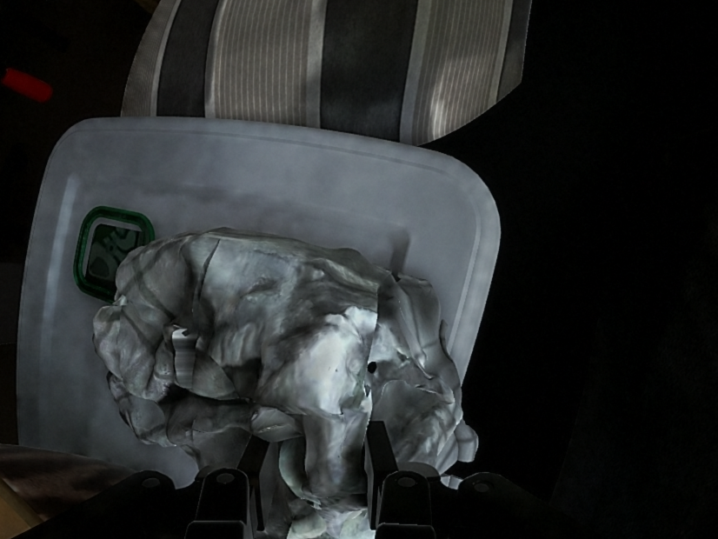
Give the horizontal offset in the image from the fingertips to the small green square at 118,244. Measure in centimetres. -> Left by 17.1 cm
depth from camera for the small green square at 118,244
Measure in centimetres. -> 27.7 cm
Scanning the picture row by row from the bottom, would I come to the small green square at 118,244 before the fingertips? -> No
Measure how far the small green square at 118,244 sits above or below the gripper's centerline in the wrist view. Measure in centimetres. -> Up by 8.2 cm
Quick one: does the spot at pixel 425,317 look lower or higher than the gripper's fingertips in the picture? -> Higher
